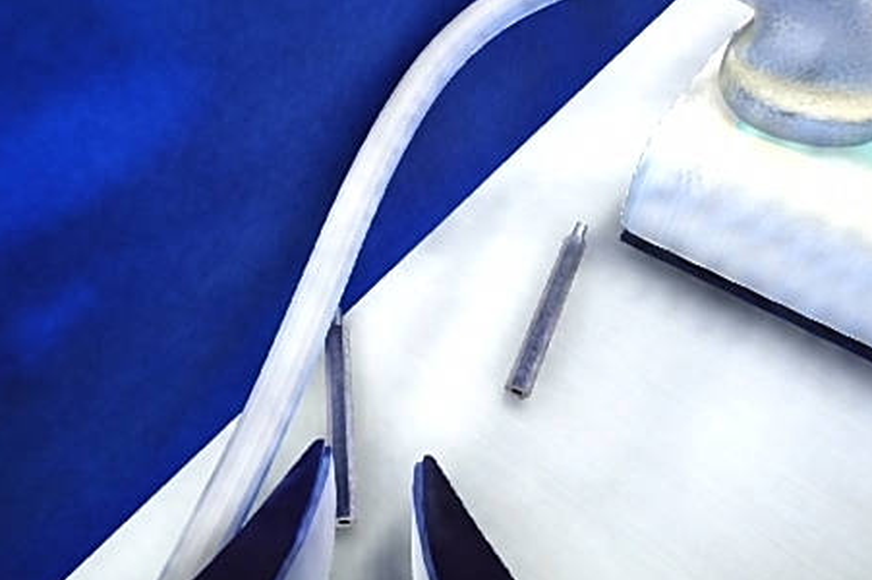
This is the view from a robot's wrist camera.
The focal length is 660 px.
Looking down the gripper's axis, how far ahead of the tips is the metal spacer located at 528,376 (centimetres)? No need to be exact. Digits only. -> 3
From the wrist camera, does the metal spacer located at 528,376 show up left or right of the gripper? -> right
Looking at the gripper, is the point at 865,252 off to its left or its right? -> right
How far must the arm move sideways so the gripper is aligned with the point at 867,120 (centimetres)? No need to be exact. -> right: 10
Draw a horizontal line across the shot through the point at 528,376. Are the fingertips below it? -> yes
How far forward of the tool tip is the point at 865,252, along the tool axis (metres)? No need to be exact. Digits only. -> 0.03
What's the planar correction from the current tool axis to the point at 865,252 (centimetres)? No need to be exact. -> right: 9 / up: 3
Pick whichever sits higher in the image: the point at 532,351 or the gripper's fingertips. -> the point at 532,351
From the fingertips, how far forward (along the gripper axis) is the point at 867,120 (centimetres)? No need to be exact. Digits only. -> 4
